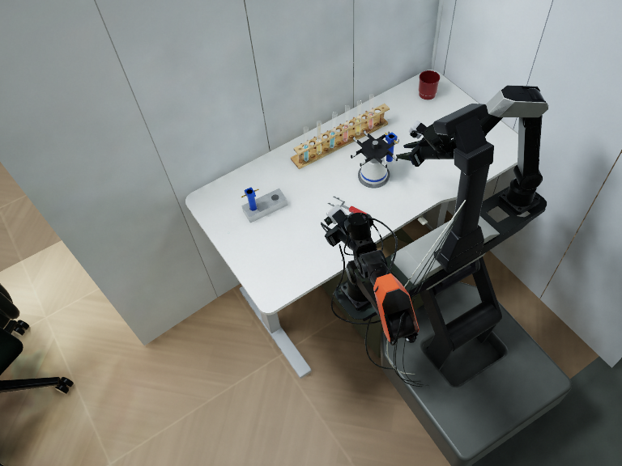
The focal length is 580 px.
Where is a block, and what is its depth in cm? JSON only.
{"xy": [266, 205], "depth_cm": 201.9}
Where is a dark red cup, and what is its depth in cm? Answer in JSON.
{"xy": [428, 84], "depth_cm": 225.2}
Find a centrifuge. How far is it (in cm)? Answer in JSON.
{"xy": [372, 167], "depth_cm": 202.2}
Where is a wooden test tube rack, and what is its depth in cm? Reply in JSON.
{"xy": [339, 138], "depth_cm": 221.1}
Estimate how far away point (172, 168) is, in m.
1.99
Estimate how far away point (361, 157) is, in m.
2.17
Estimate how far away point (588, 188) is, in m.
2.02
